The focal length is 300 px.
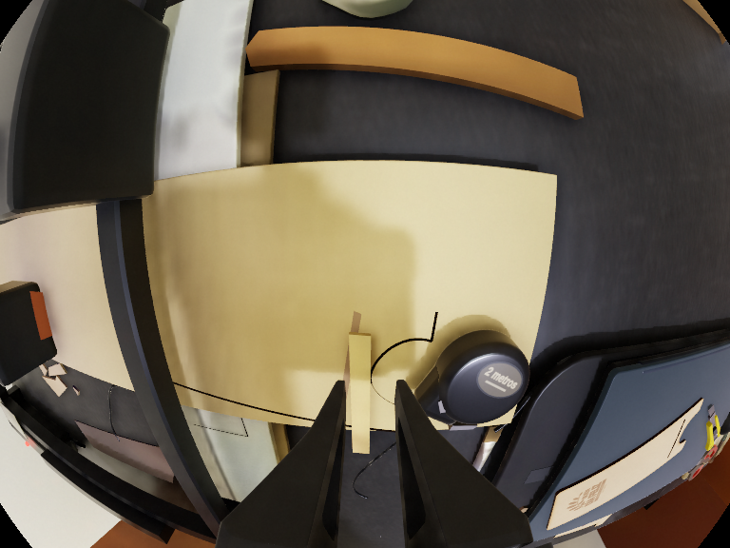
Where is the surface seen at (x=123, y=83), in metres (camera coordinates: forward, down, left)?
(0.077, -0.081, 0.103)

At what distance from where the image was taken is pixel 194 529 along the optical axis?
0.175 metres

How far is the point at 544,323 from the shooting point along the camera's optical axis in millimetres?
157

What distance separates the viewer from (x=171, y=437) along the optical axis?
133mm

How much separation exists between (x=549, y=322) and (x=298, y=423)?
168 millimetres

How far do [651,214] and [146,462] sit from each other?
51.5cm

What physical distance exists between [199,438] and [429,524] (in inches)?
8.19

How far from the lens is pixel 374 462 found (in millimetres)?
192

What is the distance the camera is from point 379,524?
218 millimetres

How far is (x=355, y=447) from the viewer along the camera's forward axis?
0.541ft

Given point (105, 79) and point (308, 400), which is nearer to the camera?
point (105, 79)

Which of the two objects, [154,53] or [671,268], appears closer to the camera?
[154,53]

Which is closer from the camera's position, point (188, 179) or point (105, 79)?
point (105, 79)

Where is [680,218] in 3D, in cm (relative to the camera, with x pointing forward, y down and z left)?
(13.1, -4.2, -24.1)

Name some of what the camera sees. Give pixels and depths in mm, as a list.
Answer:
- short tan wood strip [359,411]: 157 mm
- black tape measure [502,378]: 126 mm

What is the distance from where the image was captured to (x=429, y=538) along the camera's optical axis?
0.050 metres

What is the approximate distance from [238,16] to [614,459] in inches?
16.03

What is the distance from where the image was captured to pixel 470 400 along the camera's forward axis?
130 mm
